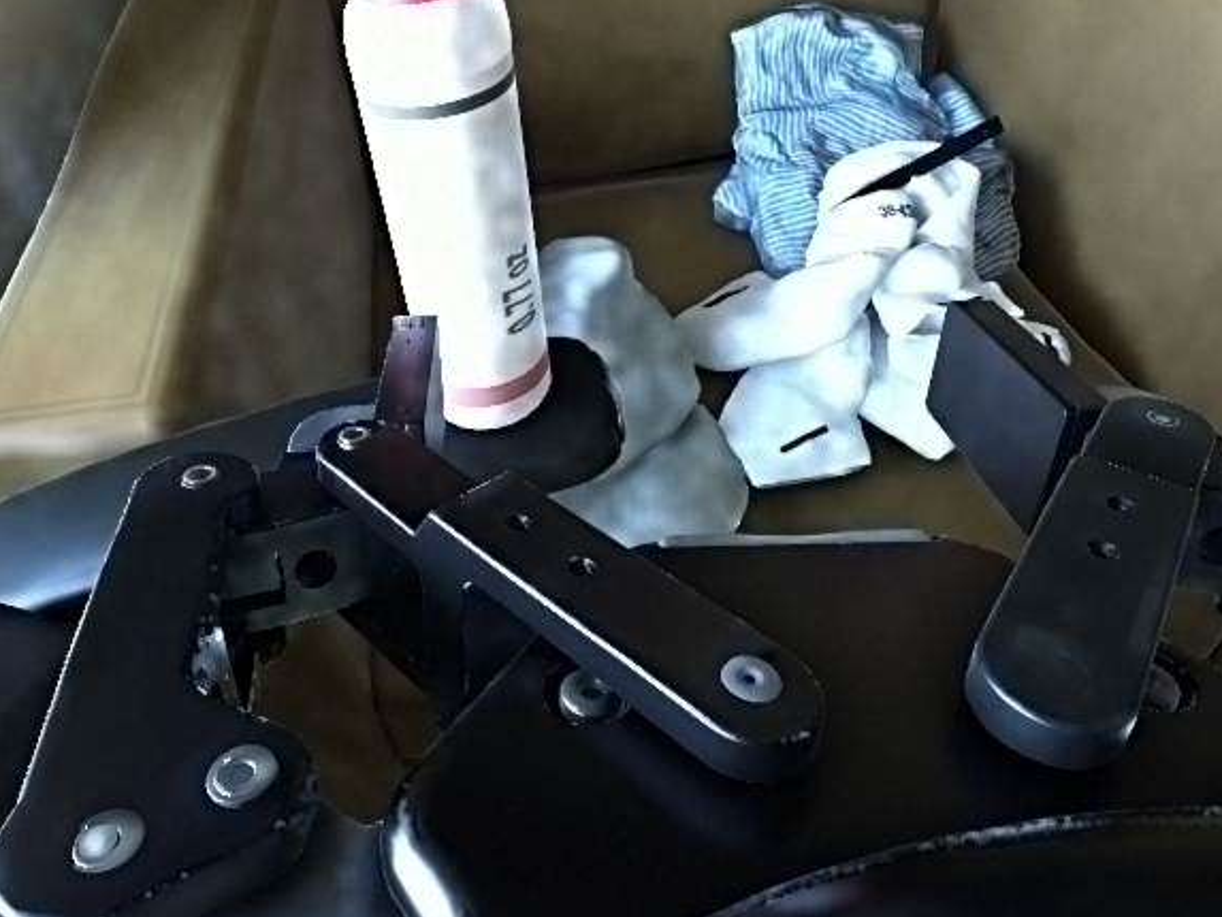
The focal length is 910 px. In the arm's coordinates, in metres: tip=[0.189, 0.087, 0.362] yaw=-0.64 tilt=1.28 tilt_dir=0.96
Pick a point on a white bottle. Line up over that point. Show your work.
White bottle: pixel (455, 116)
Spot straight below the gripper: (664, 891)
Gap right in the picture ≈ -0.040 m
Gap up in the picture ≈ 0.066 m
Picture right, in the arm's axes = (cos(yaw), sin(yaw)) = (cos(-0.64), sin(-0.64)) = (0.802, -0.597)
Picture up, in the arm's axes = (-sin(yaw), cos(yaw)) = (0.597, 0.802)
Move = gap right × picture right + gap up × picture up = -0.040 × (0.802, -0.597) + 0.066 × (0.597, 0.802) = (0.007, 0.077) m
New position = tip + move = (0.189, 0.087) + (0.007, 0.077) = (0.196, 0.164) m
Length of the move = √(0.007² + 0.077²) = 0.077 m
Lined up to begin with (within 0.02 m)? 0.077 ≥ 0.02, so no
